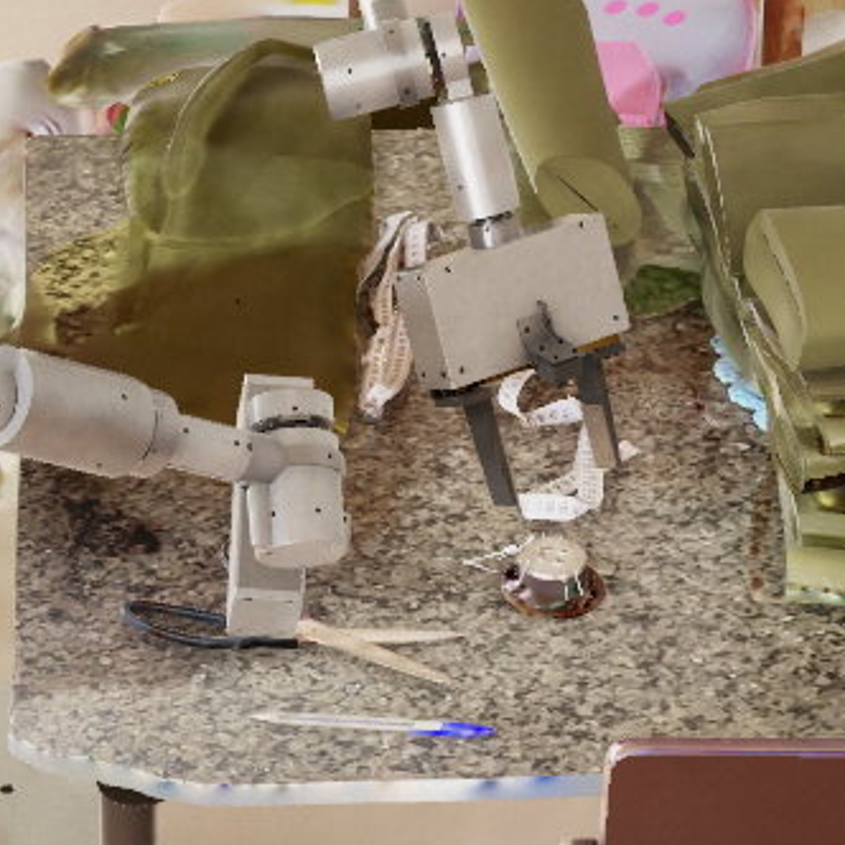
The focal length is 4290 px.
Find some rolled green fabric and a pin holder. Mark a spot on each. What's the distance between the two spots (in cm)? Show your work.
Rolled green fabric: at (556, 123), depth ~ 330.8 cm
Pin holder: at (558, 586), depth ~ 297.8 cm
Gap in the image plane ~ 35.3 cm
Depth gap = 330.8 - 297.8 = 33.0 cm
Straight-line distance = sqrt(gap in the image plane**2 + depth gap**2) = sqrt(35.3**2 + 33.0**2) = 48.3 cm
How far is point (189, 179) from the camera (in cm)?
341.8
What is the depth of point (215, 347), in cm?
324.3
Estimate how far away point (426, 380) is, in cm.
291.2
